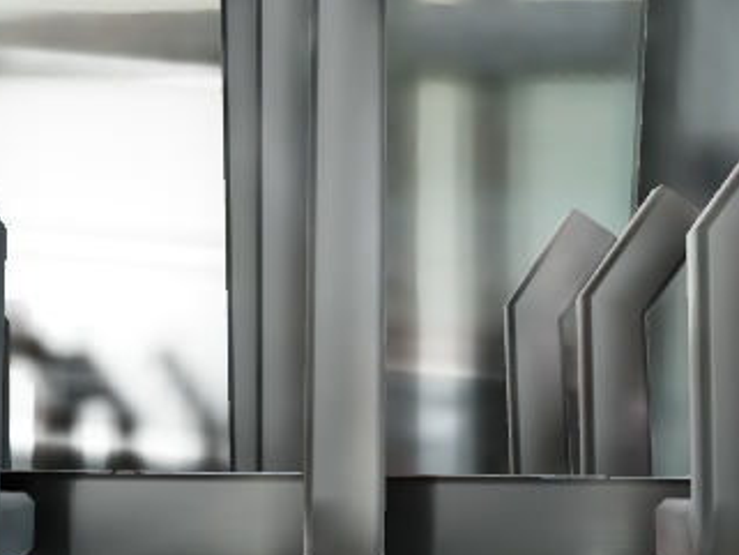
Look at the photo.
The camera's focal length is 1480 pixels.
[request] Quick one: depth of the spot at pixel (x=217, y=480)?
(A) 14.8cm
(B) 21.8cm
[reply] (B) 21.8cm
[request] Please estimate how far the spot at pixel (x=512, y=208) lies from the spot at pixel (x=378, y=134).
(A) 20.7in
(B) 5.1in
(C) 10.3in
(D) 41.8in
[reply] (B) 5.1in
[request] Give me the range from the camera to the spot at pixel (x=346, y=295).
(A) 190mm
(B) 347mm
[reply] (A) 190mm
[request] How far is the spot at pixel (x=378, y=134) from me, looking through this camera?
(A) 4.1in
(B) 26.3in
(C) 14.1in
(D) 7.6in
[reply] (D) 7.6in
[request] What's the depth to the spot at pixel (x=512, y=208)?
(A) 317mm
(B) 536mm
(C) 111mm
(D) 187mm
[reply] (A) 317mm
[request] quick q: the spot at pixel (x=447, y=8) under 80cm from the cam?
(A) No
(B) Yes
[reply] (B) Yes
